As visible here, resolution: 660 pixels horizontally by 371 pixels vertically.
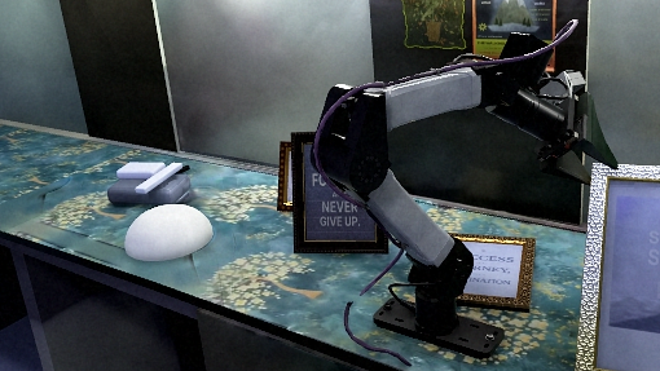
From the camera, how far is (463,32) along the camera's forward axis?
134.8 cm

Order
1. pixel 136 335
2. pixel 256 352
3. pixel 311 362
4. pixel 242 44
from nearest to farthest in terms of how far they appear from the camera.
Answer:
pixel 311 362
pixel 256 352
pixel 242 44
pixel 136 335

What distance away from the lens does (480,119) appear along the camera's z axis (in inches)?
55.05

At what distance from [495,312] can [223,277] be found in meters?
0.509

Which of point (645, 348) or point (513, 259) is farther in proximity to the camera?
point (513, 259)

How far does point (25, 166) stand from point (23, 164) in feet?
0.055

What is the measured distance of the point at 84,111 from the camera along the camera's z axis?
2223 millimetres

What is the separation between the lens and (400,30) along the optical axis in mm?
1428

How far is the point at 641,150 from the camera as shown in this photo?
1.248 m

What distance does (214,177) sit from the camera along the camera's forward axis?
1800 mm

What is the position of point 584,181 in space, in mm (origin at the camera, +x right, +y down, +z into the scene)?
(399, -7, 1064)

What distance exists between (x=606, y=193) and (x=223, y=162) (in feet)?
3.684

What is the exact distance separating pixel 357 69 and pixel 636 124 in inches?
23.74

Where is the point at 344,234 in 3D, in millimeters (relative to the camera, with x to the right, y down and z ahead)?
(29, 96, 1335)

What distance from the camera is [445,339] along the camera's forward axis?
3.388 feet

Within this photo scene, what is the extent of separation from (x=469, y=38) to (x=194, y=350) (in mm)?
1392

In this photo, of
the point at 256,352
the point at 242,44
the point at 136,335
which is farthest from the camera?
the point at 136,335

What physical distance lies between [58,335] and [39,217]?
332mm

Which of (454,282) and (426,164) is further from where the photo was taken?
(426,164)

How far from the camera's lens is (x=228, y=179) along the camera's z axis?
1782 mm

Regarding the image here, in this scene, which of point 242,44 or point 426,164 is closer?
point 426,164

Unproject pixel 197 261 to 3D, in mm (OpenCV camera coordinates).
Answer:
(-268, 154, 1366)

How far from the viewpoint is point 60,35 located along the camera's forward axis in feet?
7.122
